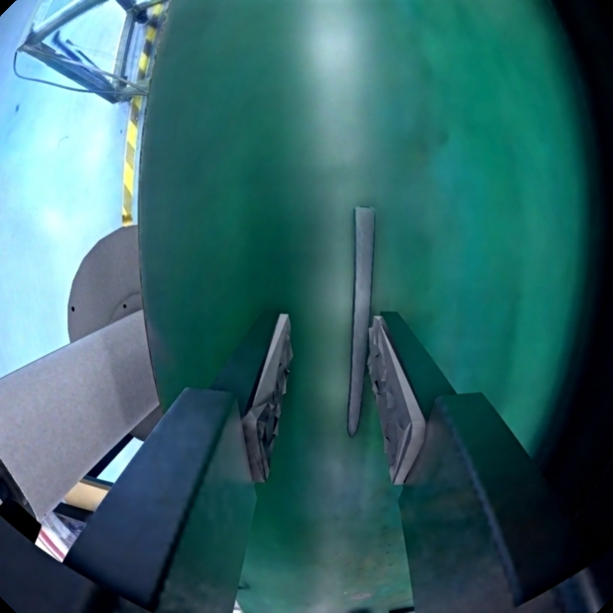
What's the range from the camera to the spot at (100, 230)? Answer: Around 84.6 cm
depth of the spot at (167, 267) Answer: Around 9.4 cm
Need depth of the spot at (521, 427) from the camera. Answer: Around 10.0 cm
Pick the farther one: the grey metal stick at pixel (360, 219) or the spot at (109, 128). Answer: The spot at (109, 128)
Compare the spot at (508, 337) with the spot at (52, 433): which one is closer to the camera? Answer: The spot at (508, 337)
